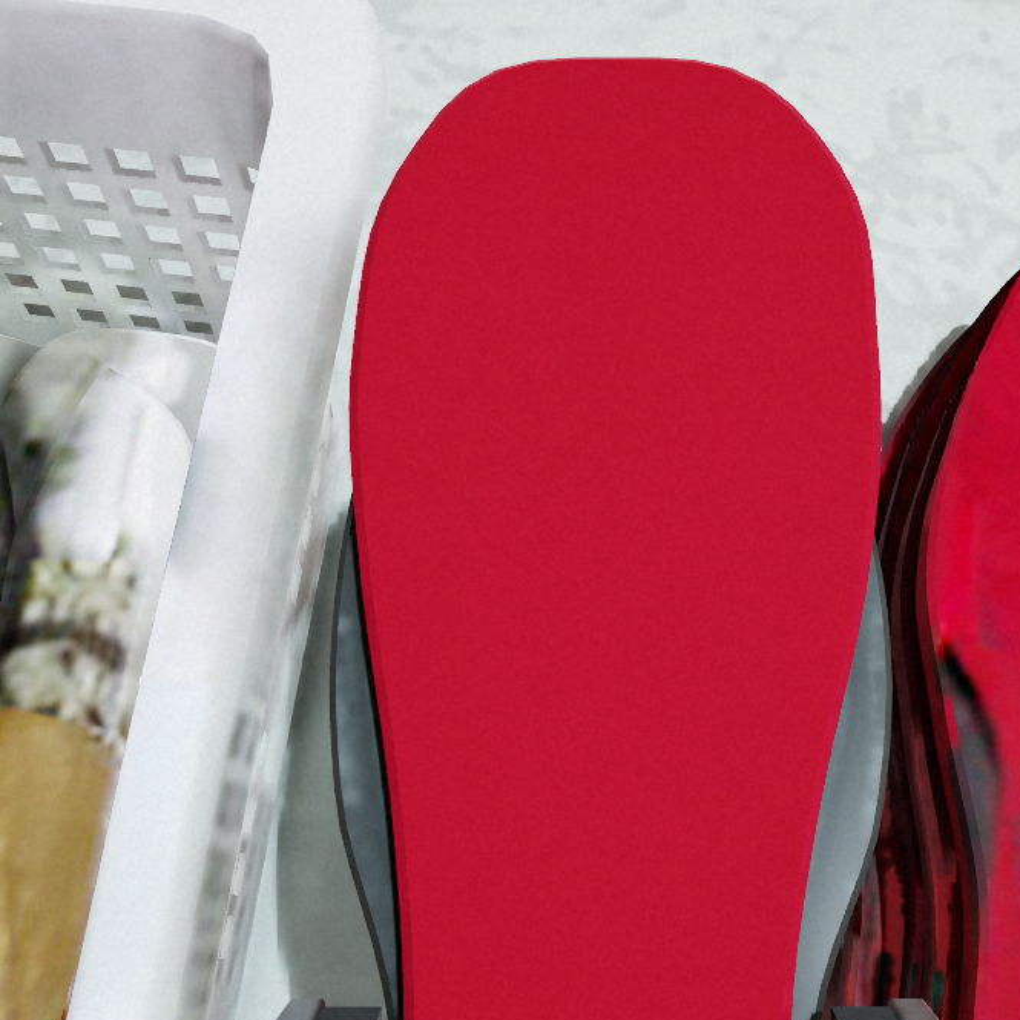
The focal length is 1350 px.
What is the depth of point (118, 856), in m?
0.213
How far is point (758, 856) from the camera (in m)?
0.177
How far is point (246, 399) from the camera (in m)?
0.236
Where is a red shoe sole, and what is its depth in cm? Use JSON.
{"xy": [565, 968], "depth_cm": 17.2}
